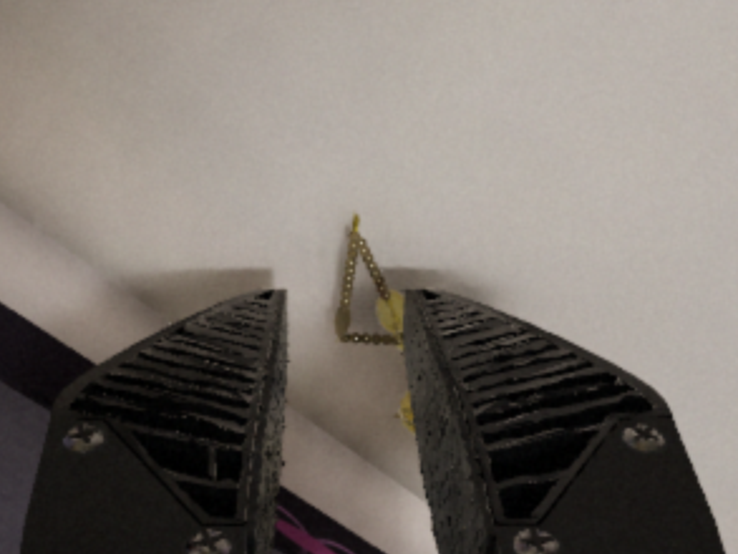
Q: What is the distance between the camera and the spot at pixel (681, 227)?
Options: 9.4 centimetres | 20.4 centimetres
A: 20.4 centimetres
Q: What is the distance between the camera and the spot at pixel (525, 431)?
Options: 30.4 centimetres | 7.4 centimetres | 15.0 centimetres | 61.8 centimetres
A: 15.0 centimetres
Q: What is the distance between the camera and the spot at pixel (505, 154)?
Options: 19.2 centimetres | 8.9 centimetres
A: 19.2 centimetres
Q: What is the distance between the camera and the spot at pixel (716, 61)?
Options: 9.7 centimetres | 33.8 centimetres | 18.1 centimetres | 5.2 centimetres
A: 18.1 centimetres
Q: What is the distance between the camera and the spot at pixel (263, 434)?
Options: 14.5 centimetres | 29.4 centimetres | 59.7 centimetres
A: 14.5 centimetres
